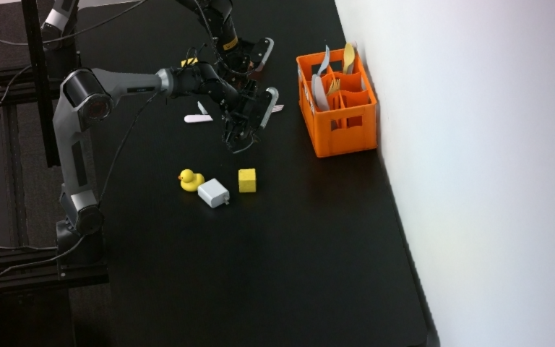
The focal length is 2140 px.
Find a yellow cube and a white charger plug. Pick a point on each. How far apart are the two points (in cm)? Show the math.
Yellow cube: at (250, 182), depth: about 445.4 cm
White charger plug: at (221, 196), depth: about 443.5 cm
Difference across the image: about 6.6 cm
Depth difference = 445.4 - 443.5 = 1.9 cm
Straight-line distance = sqrt(difference across the image^2 + depth difference^2) = sqrt(6.6^2 + 1.9^2) = 6.9 cm
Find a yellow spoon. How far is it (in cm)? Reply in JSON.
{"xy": [348, 57], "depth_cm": 460.3}
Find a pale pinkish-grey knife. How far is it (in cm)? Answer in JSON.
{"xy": [321, 106], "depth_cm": 451.1}
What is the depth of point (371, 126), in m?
4.510
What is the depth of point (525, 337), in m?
3.389
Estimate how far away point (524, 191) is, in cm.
322.7
